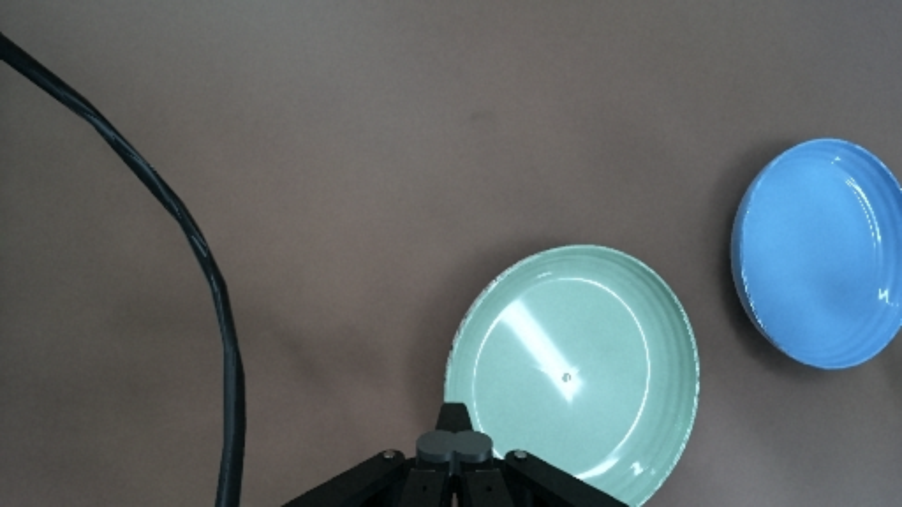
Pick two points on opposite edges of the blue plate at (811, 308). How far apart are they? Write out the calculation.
Actual span ≈ 20.2 cm
Opposite edges: (816, 139), (816, 367)
Span in pixels = 367 − 139 = 228 px
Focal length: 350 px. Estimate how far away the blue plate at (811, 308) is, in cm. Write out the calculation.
Depth = focal length × actual span ÷ span in pixels = 350 × 20.2 ÷ 228 = 31.0 cm
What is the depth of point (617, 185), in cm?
29.5
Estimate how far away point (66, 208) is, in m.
0.218
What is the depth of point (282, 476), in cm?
23.9
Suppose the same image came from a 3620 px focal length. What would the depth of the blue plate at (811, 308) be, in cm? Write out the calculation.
Depth = focal length × actual span ÷ span in pixels = 3620 × 20.2 ÷ 228 = 320.7 cm
